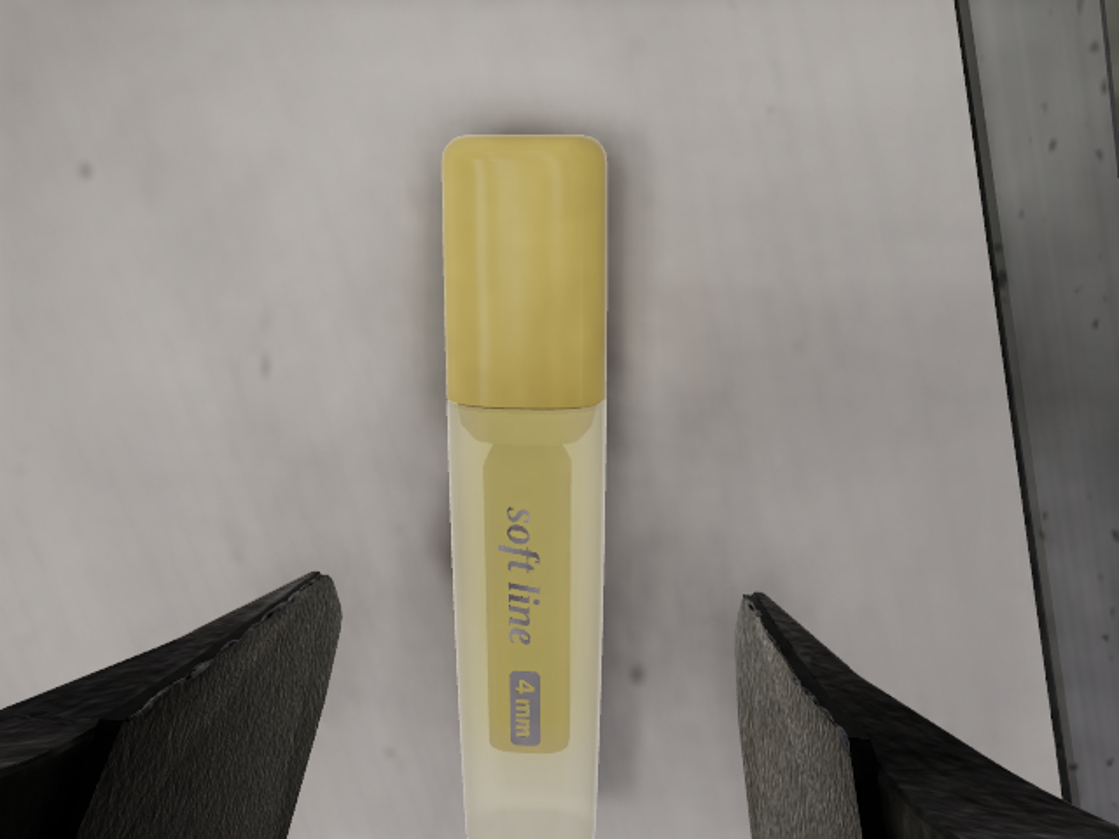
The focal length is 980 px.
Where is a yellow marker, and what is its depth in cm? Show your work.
Position in the image: (551, 507)
Edges: (454, 618), (603, 618)
Size in the image = 603 - 454 = 149 px
True size ≈ 2.4 cm
Depth = focal length * true size / size in the image = 980 * 2.4 / 149 = 15.8 cm
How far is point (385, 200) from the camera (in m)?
0.156
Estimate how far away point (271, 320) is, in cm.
16.3
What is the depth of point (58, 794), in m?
0.079
